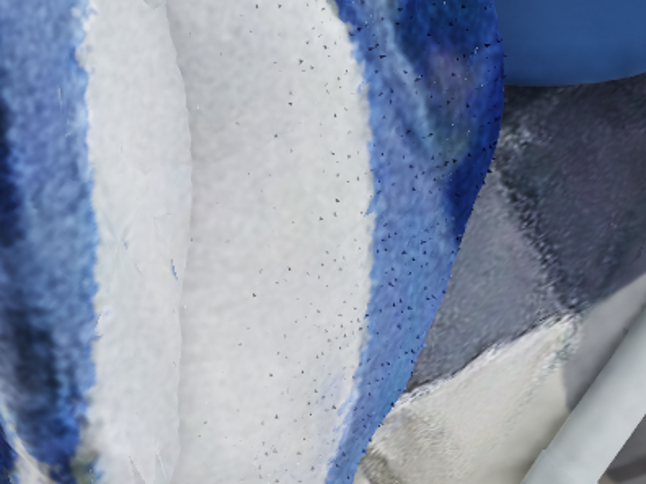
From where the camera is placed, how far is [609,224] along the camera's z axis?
1.431 feet

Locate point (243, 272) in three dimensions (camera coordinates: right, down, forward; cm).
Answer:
(-1.6, 0.6, 28.1)

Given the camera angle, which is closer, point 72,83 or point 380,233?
point 72,83

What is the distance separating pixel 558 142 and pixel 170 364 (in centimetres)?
18.4

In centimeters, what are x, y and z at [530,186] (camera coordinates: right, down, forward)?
(6.3, -1.7, 42.4)

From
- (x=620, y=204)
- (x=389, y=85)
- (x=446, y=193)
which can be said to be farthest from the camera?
(x=620, y=204)

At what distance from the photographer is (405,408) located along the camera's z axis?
0.438 m

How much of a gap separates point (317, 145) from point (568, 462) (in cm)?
21.4

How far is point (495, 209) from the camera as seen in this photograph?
16.74 inches

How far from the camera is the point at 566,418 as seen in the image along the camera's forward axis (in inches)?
18.23

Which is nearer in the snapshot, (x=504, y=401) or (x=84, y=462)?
(x=84, y=462)

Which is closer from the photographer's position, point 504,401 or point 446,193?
point 446,193

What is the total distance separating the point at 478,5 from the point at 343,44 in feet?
0.147

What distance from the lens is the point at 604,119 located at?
0.425 metres

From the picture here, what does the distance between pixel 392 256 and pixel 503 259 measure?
5.17 inches

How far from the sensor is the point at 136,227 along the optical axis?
263mm

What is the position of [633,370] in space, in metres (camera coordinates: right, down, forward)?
(0.100, 0.042, 0.448)

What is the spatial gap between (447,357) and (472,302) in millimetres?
19

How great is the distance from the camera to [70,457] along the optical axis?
0.267m

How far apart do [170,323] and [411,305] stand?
0.064 m

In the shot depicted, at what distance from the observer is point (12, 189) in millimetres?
240

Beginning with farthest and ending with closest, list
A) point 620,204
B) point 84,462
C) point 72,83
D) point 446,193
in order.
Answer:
point 620,204, point 446,193, point 84,462, point 72,83

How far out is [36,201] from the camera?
24.3 cm
